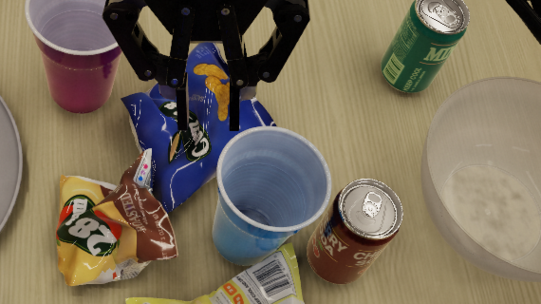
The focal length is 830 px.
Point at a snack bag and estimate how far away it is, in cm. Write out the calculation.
Pixel: (124, 228)
Edge pixels: (56, 236), (163, 207)
Apparent size = √((163 − 56)² + (236 − 207)²) = 111 px
True size ≈ 9.3 cm
Distance = focal length × true size ÷ apparent size = 830 × 9.3 ÷ 111 = 69.5 cm
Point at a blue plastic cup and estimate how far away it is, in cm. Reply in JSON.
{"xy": [273, 193], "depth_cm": 72.9}
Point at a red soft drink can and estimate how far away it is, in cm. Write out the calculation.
Pixel: (348, 221)
Edge pixels: (327, 209), (380, 253)
Apparent size = √((380 − 327)² + (253 − 209)²) = 69 px
True size ≈ 5.6 cm
Distance = focal length × true size ÷ apparent size = 830 × 5.6 ÷ 69 = 67.4 cm
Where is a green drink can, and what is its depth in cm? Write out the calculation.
Pixel: (421, 39)
Edge pixels: (400, 24), (448, 57)
Apparent size = √((448 − 400)² + (57 − 24)²) = 58 px
True size ≈ 5.6 cm
Distance = focal length × true size ÷ apparent size = 830 × 5.6 ÷ 58 = 80.1 cm
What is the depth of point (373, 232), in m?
0.656
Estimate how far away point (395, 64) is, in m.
0.827
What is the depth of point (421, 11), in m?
0.778
